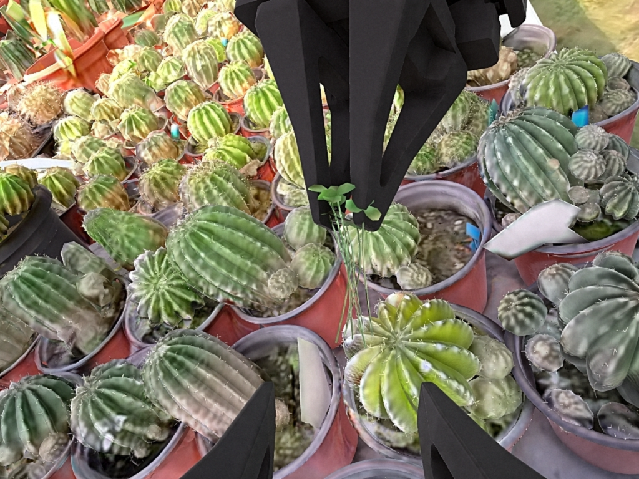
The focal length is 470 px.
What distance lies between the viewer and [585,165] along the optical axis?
0.304 meters

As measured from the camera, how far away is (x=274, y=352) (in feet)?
1.261

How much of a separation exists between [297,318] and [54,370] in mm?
248

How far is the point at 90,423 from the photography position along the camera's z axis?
0.331 meters

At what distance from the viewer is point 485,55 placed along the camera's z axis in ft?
0.586

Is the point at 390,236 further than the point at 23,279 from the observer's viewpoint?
No

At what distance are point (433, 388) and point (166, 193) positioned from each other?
528 millimetres

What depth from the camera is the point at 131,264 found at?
0.503 m

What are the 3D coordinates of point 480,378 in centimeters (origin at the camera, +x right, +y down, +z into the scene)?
(9.5, 8.3, 27.7)

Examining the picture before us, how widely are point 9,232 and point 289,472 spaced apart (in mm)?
570

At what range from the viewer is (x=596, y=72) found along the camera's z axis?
37.9cm

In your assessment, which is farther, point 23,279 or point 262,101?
point 262,101

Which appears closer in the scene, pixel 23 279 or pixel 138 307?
pixel 138 307

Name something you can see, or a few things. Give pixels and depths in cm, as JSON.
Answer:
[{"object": "white label", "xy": [547, 214], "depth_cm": 29.5}, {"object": "clover weed", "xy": [329, 193], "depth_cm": 15.2}]

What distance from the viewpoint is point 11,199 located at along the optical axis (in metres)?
0.533

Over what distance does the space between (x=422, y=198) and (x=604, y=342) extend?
218 mm

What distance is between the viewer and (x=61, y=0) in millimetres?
1003

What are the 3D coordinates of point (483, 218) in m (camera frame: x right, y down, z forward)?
(0.126, -0.016, 0.356)
